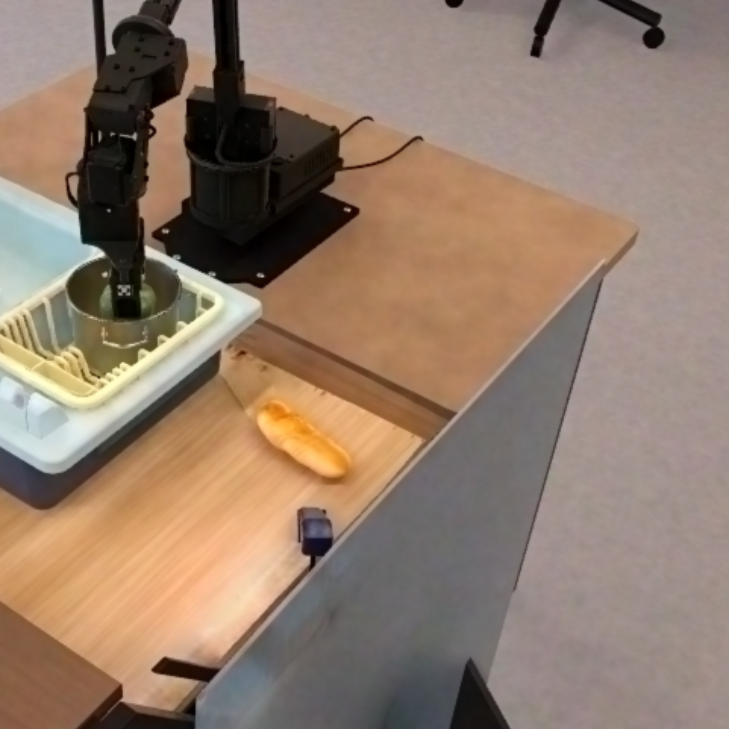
Between the yellow dish rack seen at column 90, row 397 and pixel column 40, row 297, how far is it? approximately 14.0 centimetres
the yellow dish rack seen at column 90, row 397 vs pixel column 15, row 199, which is further away pixel column 15, row 199
Give the 3D distance separating pixel column 225, row 308 and pixel column 156, row 152. approximately 55.3 centimetres
depth from camera for pixel column 499, row 717 approximately 145.6 centimetres
Let me know whether pixel column 319, row 108 is farther from the camera than 79 centimetres. yes
Are the camera and pixel column 150, row 369 separated by more than 50 centimetres? yes
What's the camera depth reading for pixel column 225, row 308? approximately 104.0 centimetres
In this picture, how far from the camera is pixel column 156, row 152? approximately 152.8 centimetres
